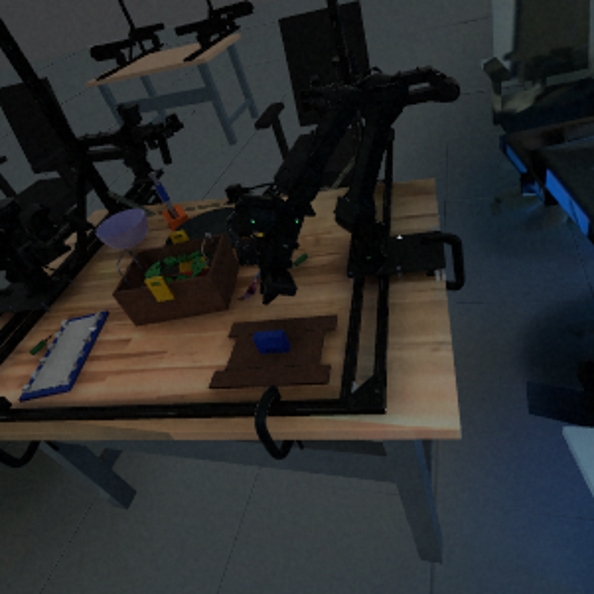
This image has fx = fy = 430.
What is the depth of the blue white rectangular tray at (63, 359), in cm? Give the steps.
Actual size: about 23.2 cm
Edge pixels: (40, 398), (92, 313)
Size in the image = sqrt((92 - 40)^2 + (398 - 313)^2) = 100 px
Distance from the camera = focal length * actual size / size in the image = 430 * 23.2 / 100 = 99.8 cm
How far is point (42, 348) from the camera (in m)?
1.041
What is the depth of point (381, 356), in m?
0.766
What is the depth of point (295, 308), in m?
0.943
